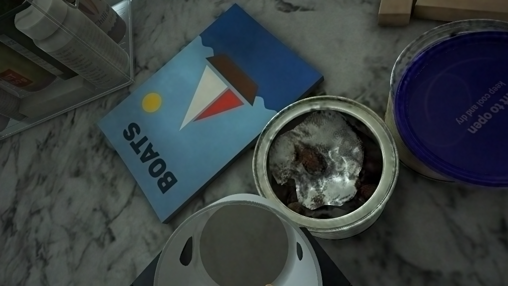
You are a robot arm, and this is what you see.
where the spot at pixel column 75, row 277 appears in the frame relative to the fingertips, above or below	Below.
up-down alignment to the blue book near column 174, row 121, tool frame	21 millimeters down.
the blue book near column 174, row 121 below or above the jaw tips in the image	Above.
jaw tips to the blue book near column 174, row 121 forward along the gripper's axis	169 millimeters.
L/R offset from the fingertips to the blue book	73 millimeters left.
